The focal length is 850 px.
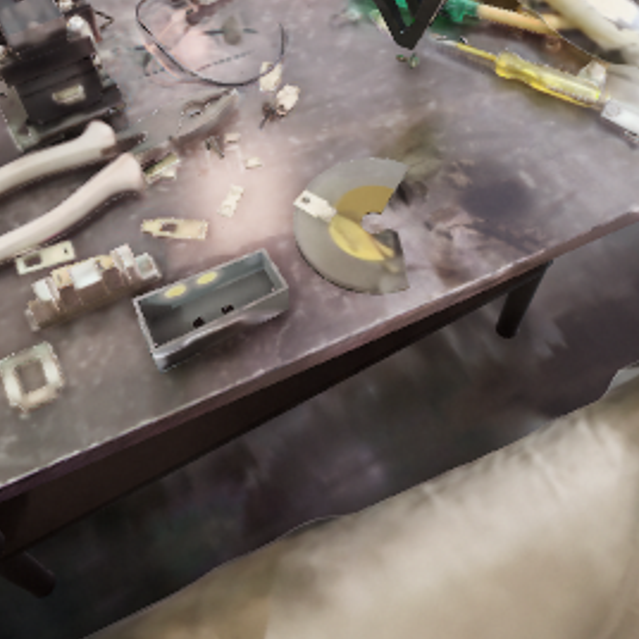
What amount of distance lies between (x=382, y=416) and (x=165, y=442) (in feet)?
0.975

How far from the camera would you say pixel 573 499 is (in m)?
0.603

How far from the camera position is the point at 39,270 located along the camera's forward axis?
51.5 cm

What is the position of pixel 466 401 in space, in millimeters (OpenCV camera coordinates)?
(179, 99, 1030)

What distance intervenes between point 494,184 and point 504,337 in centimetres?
55.0

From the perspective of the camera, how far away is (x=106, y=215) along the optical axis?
0.534 metres

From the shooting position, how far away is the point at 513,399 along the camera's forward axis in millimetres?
1031

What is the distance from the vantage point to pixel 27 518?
79.6cm

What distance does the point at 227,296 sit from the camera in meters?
0.502

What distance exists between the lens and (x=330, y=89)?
1.907ft

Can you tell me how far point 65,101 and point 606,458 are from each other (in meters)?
0.441

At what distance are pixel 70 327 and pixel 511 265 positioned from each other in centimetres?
26.5

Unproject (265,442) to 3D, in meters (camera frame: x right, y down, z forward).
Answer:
(-0.062, 0.144, 1.009)

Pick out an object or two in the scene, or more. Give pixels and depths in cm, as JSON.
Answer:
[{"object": "black contactor", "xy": [58, 72], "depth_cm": 52.8}, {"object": "pliers", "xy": [153, 127], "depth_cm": 55.0}, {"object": "grey disc", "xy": [334, 261], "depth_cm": 51.4}, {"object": "grey cover", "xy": [258, 289], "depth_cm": 50.3}]

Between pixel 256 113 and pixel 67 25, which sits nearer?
pixel 67 25

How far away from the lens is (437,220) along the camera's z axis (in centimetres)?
53.0
